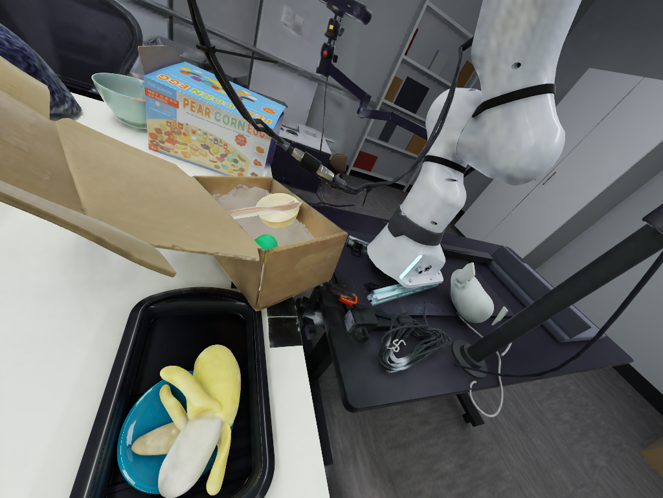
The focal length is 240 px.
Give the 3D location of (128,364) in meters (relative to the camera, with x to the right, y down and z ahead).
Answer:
(-0.210, 0.120, 0.251)

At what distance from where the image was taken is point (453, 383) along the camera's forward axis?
1.618 feet

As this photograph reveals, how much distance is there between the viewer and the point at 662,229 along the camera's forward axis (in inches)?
6.89

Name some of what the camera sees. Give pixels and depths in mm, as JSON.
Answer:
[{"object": "brown cardboard box", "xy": [98, 193], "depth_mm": 196}, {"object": "plush banana", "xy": [186, 447], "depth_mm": 209}]

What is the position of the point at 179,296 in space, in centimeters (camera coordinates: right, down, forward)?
(-20.6, 6.4, 32.9)

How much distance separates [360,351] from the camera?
18.31 inches

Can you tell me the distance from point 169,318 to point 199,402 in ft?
0.503

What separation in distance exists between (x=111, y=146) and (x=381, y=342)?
0.497 m

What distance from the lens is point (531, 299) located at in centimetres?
86.5

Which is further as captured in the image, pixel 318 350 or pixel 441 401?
pixel 441 401

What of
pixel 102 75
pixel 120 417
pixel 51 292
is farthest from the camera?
pixel 102 75

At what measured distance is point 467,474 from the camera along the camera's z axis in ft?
3.508

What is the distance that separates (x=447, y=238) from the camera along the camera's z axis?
3.470 feet

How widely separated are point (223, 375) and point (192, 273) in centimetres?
20.5

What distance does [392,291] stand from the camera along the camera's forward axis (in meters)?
0.576

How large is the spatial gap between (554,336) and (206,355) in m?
1.009

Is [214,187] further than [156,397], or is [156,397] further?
[214,187]

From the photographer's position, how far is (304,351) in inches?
43.81
